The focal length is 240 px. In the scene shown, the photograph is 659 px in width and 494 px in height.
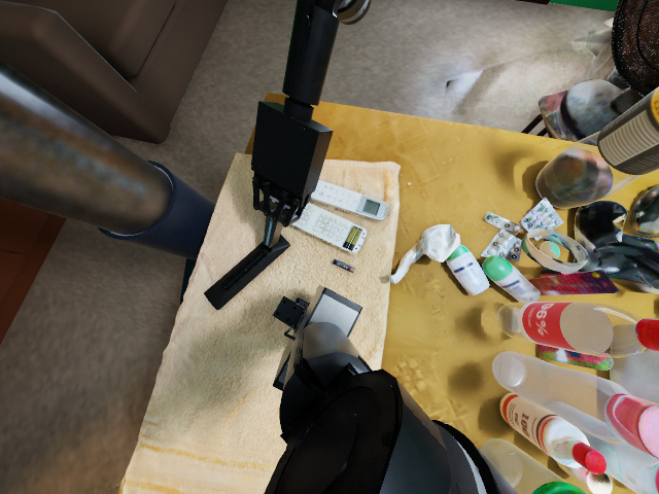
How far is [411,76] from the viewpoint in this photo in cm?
148.1

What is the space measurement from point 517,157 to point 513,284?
27.9 centimetres

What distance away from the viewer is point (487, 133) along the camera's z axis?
1.614ft

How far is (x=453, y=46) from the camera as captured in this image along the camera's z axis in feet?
4.94

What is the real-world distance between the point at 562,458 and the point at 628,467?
60 millimetres

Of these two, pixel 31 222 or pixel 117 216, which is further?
pixel 31 222

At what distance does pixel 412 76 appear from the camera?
4.856 ft

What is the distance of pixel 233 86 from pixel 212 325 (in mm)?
1682

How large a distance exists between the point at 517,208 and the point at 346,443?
1.812ft

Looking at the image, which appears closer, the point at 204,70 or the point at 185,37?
the point at 185,37

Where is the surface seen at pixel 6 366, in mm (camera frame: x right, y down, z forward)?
(-1590, 598, 1297)

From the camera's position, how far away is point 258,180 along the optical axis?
1.219 feet

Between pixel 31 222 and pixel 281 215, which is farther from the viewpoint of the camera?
pixel 31 222

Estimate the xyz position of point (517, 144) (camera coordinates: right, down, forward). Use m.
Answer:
(0.406, -0.219, 0.479)

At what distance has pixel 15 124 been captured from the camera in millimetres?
255

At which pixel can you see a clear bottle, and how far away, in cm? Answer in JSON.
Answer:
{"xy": [604, 329], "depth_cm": 22.9}

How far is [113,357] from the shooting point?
125.5cm

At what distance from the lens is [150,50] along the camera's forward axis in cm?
131.3
